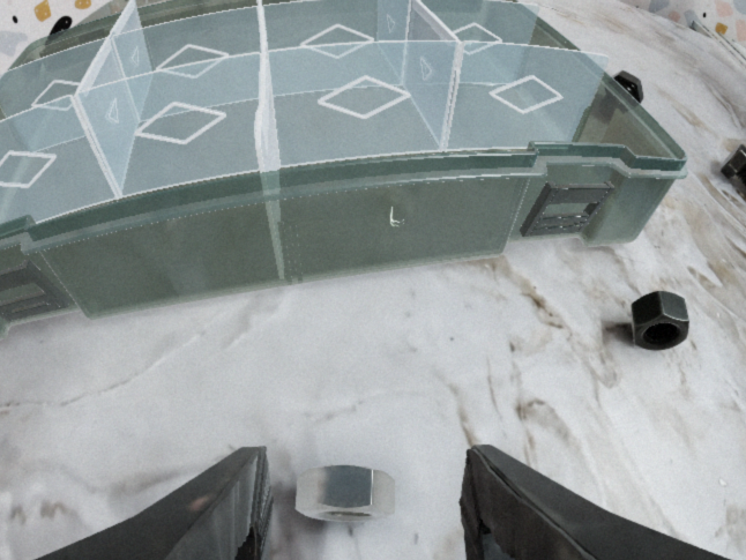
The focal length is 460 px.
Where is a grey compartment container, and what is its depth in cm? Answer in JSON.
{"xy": [125, 127], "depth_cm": 14.8}
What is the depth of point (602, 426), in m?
0.132
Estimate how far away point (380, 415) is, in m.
0.134
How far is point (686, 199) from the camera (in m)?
0.196
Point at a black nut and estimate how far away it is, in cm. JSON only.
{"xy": [669, 315], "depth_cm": 12.9}
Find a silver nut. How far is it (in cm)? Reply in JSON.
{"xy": [358, 495], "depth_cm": 10.0}
